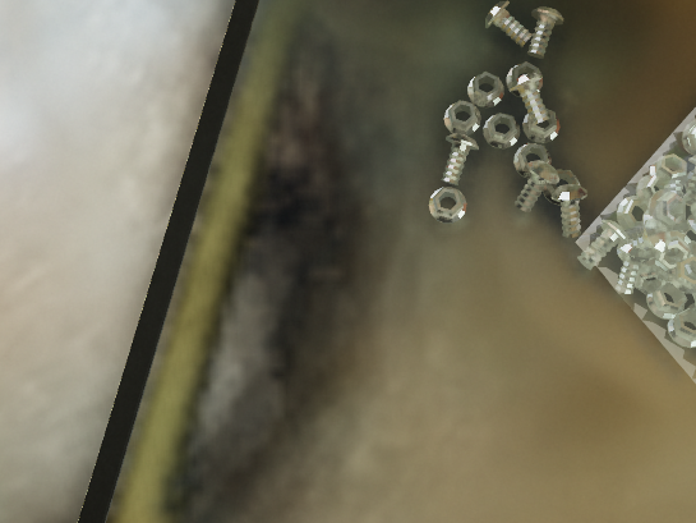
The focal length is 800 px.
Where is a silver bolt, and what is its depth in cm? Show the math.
Location: (565, 192)
Endpoints: (569, 184), (569, 237)
Size in pixels = 237 - 184 = 53 px
Real size ≈ 1.6 cm
Depth = focal length * real size / size in pixels = 800 * 1.6 / 53 = 24.2 cm
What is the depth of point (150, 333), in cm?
21.2
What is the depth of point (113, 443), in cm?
20.6
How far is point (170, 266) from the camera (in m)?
0.217
